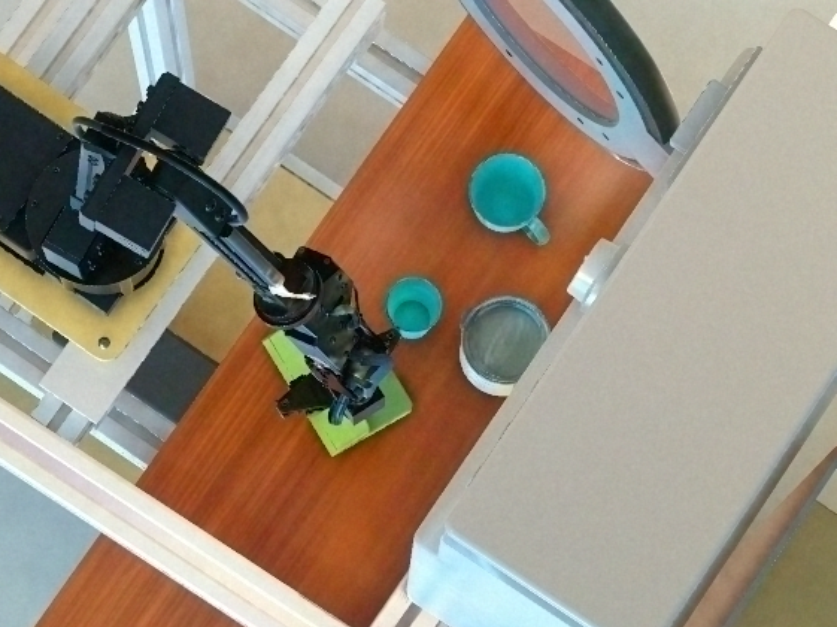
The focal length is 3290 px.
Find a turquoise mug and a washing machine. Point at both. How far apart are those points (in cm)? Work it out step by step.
Turquoise mug: pixel (511, 203), depth ≈ 245.1 cm
Washing machine: pixel (748, 253), depth ≈ 194.9 cm
Difference across the image ≈ 12.9 cm
Depth difference = 245.1 − 194.9 = 50.2 cm
Total distance = √(difference across the image² + depth difference²) = √(12.9² + 50.2²) = 51.8 cm
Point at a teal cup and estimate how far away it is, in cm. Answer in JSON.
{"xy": [421, 314], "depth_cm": 243.3}
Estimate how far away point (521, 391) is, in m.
2.034
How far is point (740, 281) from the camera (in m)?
1.946
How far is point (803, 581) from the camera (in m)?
2.554
